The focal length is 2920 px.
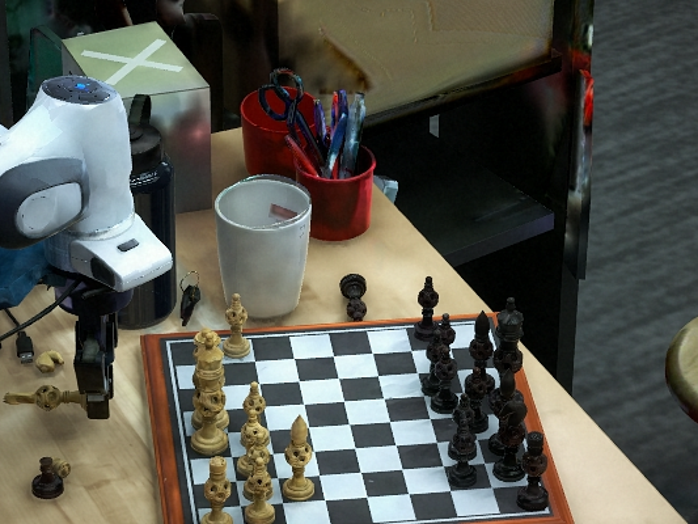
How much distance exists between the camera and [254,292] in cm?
300.1

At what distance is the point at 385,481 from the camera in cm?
276.1

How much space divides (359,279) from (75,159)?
49.3cm

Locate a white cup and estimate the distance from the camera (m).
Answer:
(254, 232), 2.956 m

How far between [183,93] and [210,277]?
20.1 cm

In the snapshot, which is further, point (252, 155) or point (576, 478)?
point (252, 155)

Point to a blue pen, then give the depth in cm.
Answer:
(335,149), 315.1 cm

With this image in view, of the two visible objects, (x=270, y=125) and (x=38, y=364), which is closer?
(x=38, y=364)

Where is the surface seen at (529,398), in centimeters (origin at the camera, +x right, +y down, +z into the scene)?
(17.8, 13.5, 288.6)

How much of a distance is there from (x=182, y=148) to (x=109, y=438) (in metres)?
0.435

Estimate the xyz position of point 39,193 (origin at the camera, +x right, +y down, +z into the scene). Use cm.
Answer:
(-27.7, -6.2, 261.7)

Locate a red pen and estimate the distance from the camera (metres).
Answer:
(300, 152), 3.139 metres

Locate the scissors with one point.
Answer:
[284, 96]

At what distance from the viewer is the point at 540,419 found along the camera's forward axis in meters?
2.882

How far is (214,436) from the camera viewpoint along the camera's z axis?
9.160ft

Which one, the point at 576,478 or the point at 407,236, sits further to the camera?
the point at 407,236

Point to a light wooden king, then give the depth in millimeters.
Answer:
(211, 358), 2744 millimeters

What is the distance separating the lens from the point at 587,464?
2.820 meters

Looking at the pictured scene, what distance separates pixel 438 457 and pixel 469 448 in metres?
0.068

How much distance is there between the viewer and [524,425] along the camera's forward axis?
9.319 ft

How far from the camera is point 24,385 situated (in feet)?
9.596

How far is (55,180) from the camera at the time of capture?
2.623 metres
